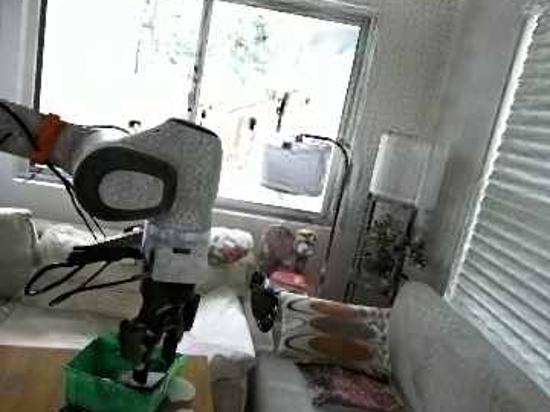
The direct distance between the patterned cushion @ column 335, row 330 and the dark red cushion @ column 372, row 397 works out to 0.28 metres.
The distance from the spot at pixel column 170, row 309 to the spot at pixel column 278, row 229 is 1.67 metres.
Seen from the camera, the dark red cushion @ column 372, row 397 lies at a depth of 1.53 metres.
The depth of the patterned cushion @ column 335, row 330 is 1.74 metres.
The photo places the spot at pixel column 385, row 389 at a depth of 1.58 metres.
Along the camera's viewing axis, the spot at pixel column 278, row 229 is 2.22 metres out.
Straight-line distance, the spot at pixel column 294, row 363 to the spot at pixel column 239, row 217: 0.84 metres.
